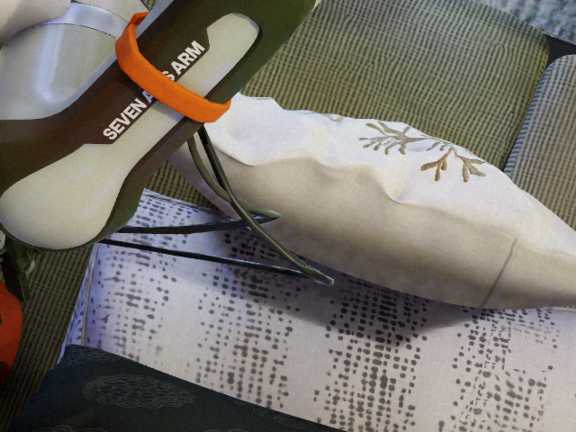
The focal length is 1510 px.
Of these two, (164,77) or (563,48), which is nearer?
(164,77)

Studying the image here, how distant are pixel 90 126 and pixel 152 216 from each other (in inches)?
23.44

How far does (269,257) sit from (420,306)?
146 mm

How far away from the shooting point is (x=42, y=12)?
35.26 inches

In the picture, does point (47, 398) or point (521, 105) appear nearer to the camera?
point (47, 398)

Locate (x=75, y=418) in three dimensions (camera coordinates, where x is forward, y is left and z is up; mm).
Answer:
(1160, 164, -156)

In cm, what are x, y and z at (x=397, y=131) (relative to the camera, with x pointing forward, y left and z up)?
(117.3, -8.5, 6.5)

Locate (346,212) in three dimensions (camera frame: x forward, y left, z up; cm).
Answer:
(115.7, -4.5, 0.2)

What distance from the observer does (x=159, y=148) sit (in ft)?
2.73

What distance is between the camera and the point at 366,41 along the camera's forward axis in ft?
5.10

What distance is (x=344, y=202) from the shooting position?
1.15 meters

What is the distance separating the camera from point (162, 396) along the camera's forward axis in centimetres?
120.3

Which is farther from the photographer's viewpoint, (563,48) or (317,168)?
(563,48)

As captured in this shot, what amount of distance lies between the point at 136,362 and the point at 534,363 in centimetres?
36.0

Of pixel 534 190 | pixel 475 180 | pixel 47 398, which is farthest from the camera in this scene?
pixel 534 190

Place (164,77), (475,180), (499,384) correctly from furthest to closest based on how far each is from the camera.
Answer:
(499,384) → (475,180) → (164,77)

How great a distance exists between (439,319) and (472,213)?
0.27m

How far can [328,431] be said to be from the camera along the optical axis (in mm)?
1233

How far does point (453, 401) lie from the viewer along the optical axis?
1.35 m

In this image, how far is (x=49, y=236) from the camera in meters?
0.87

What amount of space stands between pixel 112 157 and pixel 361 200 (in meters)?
0.34

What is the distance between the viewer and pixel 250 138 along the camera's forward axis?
1.15m

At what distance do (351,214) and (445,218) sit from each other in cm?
7.4
